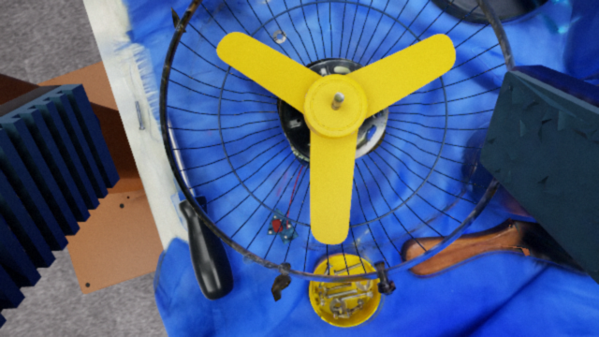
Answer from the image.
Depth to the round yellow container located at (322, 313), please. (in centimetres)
approx. 34 cm
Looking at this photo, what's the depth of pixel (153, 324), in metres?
approx. 1.10 m
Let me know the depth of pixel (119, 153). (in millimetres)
approx. 572 mm
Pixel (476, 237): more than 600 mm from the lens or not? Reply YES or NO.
NO
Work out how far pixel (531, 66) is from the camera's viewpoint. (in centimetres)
approx. 7 cm
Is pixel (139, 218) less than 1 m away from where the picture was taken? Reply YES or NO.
YES
